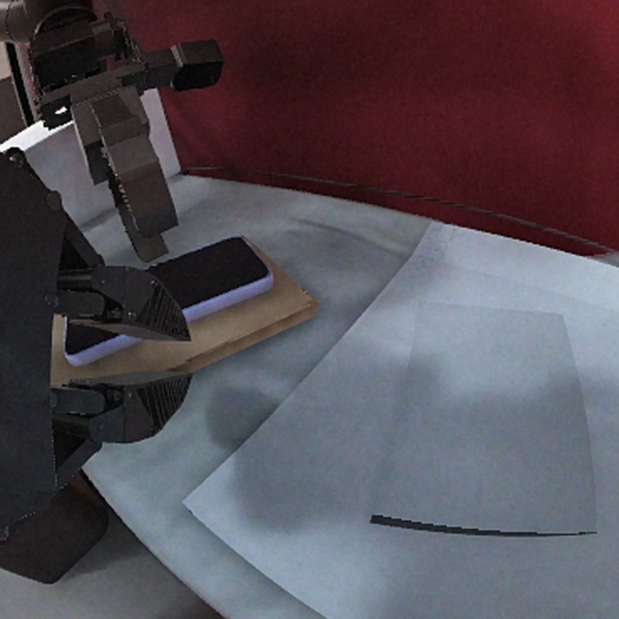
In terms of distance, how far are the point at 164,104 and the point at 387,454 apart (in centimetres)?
86.0

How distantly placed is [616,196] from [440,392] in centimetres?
41.1

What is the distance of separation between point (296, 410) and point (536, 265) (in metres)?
0.215

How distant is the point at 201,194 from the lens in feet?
1.468

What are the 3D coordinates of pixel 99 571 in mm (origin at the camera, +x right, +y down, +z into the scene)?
(-220, 285, 265)

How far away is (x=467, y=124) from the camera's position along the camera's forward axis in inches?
16.26

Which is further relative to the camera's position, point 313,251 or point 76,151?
point 76,151

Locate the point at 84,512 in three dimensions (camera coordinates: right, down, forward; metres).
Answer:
(-0.226, 0.211, 0.275)

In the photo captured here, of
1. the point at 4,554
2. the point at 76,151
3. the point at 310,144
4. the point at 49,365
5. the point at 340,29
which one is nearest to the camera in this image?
the point at 49,365

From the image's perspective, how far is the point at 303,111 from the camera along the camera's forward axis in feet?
1.838

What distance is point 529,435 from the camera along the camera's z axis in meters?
0.147

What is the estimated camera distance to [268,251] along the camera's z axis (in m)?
0.322

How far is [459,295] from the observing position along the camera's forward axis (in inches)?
9.47

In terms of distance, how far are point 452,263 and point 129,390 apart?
24.7 centimetres

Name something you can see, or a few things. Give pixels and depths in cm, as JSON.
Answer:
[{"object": "white paper", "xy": [328, 455], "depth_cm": 16.3}, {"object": "brown envelope", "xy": [268, 332], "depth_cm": 23.8}]

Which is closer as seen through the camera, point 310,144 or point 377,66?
point 377,66

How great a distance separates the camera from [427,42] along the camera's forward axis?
36.7cm

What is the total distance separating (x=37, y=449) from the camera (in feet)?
0.196
